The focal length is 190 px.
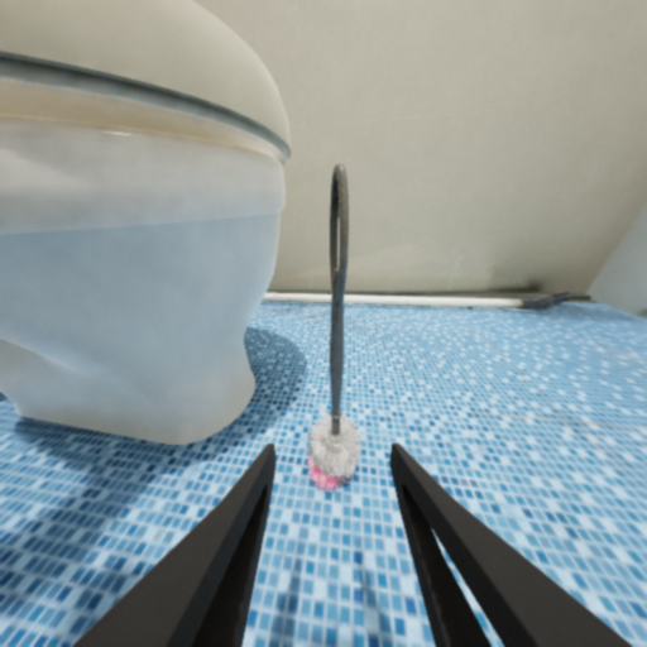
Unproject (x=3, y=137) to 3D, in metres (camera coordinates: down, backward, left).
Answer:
(-0.086, -0.089, 0.148)

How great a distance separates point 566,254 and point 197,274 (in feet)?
4.064

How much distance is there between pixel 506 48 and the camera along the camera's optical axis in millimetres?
541

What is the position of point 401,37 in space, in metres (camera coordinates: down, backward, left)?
(-0.822, -0.554, -0.223)

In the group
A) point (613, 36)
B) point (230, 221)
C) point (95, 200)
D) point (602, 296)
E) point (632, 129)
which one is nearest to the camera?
point (95, 200)

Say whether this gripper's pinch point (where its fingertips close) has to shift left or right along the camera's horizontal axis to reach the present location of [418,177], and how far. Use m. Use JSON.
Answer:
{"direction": "right", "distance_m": 0.342}

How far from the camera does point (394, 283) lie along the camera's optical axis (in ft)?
2.944

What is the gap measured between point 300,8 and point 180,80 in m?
0.888

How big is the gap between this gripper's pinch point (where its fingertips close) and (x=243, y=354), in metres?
0.323

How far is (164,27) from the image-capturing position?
9.7 centimetres

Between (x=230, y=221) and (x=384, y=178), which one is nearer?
(x=230, y=221)

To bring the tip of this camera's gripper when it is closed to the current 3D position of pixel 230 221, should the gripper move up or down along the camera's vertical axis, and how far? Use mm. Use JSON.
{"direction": "up", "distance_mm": 151}

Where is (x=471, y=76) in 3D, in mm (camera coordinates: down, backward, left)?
(-733, -572, -440)

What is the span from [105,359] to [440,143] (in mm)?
1004

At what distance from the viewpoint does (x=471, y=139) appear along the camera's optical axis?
636 mm

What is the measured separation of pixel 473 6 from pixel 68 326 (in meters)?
1.106

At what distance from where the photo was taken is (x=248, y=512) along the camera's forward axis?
0.205ft

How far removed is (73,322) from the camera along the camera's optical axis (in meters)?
0.164

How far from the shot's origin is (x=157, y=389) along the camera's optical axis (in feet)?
0.869

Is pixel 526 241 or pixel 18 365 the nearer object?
pixel 18 365

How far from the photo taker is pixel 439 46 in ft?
1.815

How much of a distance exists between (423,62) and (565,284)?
97.3cm

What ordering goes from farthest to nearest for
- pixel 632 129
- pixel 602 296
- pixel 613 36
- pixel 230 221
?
1. pixel 602 296
2. pixel 632 129
3. pixel 613 36
4. pixel 230 221

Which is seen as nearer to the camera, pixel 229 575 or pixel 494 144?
pixel 229 575

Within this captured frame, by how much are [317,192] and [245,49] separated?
2.335ft

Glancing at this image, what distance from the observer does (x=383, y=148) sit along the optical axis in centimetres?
67.4

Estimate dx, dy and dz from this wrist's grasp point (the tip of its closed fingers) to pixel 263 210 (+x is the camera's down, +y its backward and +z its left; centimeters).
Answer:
(-17.3, -9.1, 6.3)
